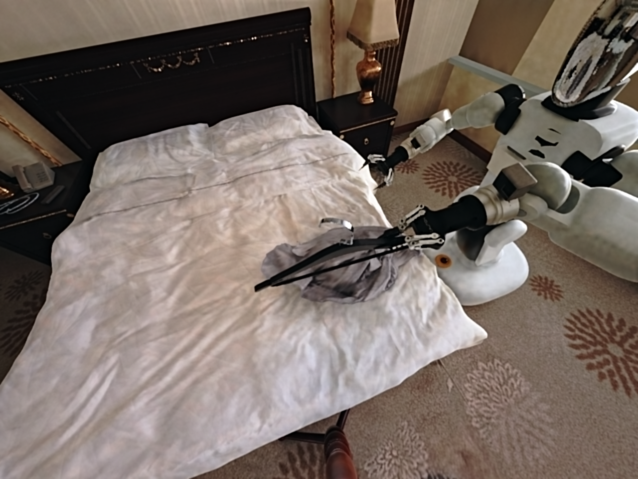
Prompt: how far the black clothes hanger seen at 352,246 from the reddish-brown wooden clothes stand seen at 342,469
Report lengths in inches. Reply in plain English.
Response: About 23.2 inches.

Prompt: Depth of the surface at 231,63 from the viewer? Report lengths in inches. Reply in plain English.
Response: 59.0 inches.

Prompt: From where this photo was taken, how far away is the reddish-brown wooden clothes stand seen at 342,469? Report lengths in inches. Reply in plain English.
Response: 20.7 inches.

Prompt: What's the range from the camera to the bedside lamp seen at 371,31? Report lengths in inches. Reply in plain English.
Response: Approximately 54.1 inches.

Prompt: What's the depth to the white pillow seen at 138,159? Report lengths in inches. Reply in plain English.
Response: About 59.1 inches.

